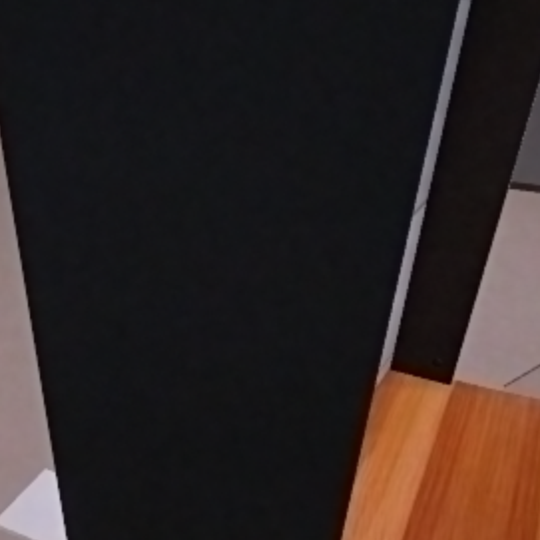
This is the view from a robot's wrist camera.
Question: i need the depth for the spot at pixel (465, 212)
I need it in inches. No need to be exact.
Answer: 16 inches

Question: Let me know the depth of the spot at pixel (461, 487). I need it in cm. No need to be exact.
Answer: 35 centimeters

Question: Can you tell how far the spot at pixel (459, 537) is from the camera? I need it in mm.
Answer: 314 millimeters

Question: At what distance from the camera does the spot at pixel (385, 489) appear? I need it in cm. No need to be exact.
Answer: 34 centimeters

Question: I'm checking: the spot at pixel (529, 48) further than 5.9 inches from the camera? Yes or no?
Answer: Yes

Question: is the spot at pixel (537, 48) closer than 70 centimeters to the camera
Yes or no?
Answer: Yes

